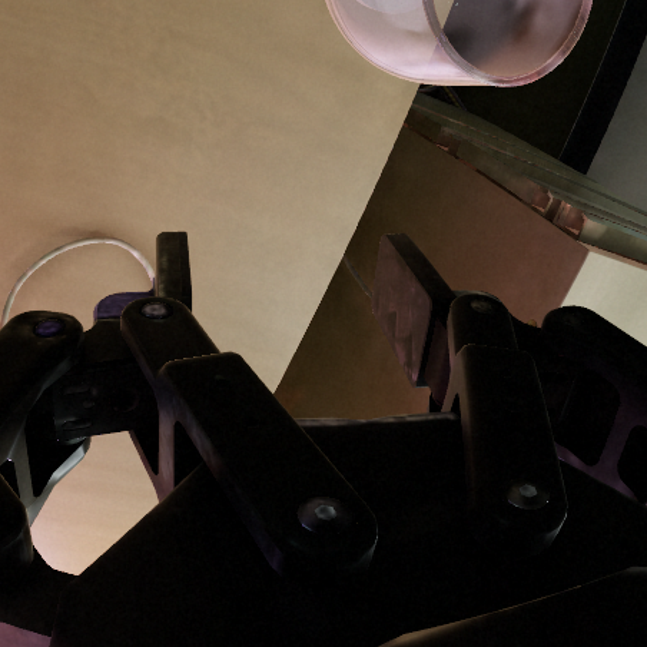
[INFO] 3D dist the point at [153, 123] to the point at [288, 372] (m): 0.599
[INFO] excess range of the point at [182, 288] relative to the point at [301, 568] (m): 0.062
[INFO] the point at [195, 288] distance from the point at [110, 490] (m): 0.148
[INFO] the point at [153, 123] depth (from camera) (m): 0.288
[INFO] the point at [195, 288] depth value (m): 0.342
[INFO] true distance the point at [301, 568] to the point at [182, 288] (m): 0.074
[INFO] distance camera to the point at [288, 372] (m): 0.867
